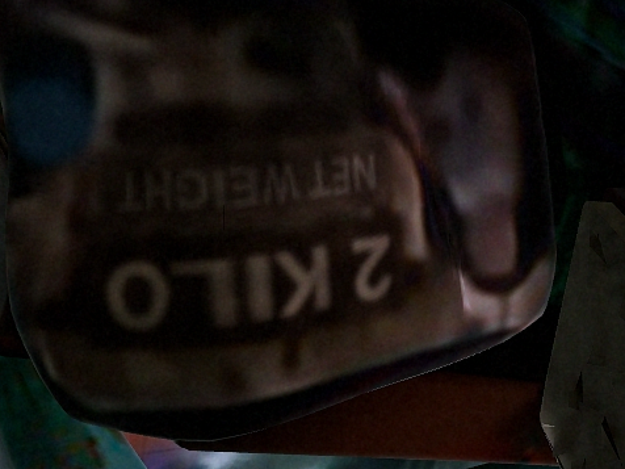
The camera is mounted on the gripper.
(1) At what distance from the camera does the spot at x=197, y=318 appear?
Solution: 131 millimeters.
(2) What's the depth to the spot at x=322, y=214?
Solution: 138 millimeters.
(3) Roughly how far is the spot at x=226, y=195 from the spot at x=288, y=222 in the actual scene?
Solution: 12 millimeters.
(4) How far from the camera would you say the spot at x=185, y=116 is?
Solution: 129 millimeters.
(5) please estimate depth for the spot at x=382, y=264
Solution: 145 millimeters.
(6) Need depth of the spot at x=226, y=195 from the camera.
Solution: 130 millimeters.
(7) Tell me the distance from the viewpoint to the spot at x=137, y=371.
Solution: 133 millimeters.
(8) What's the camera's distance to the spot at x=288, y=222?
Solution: 135 millimeters.
